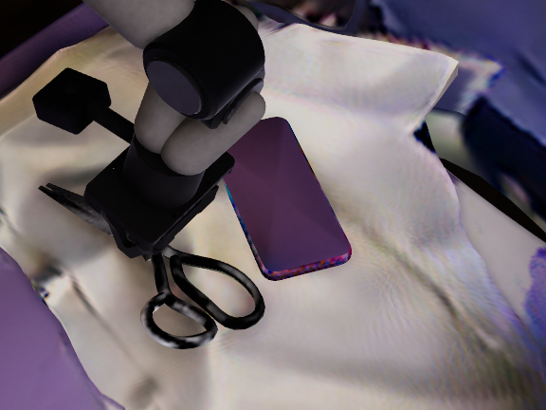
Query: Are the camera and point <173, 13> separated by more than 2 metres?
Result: no
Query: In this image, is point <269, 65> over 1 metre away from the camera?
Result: yes
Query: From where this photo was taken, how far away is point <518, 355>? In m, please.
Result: 1.42
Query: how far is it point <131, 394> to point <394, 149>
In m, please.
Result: 0.32
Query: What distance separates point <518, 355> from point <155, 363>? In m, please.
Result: 0.27
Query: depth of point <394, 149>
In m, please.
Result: 1.56
